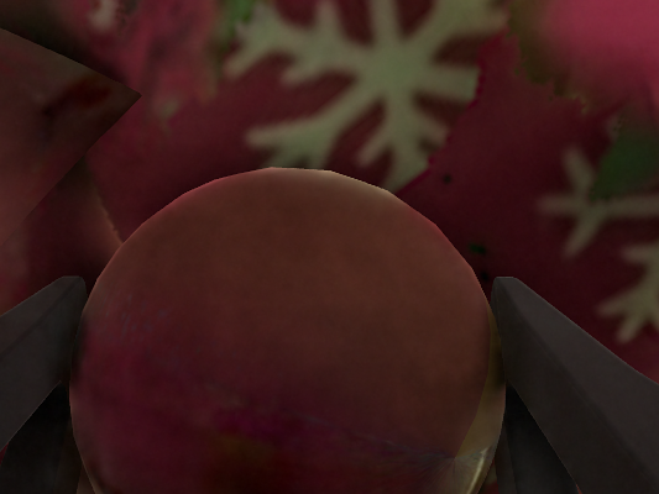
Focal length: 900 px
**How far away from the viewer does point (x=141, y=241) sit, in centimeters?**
10 cm

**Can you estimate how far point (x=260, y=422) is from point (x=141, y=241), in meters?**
0.03 m

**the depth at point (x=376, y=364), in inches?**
4 in

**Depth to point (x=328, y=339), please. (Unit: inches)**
4 in

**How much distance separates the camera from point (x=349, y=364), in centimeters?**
9 cm

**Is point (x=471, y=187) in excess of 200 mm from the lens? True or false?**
false

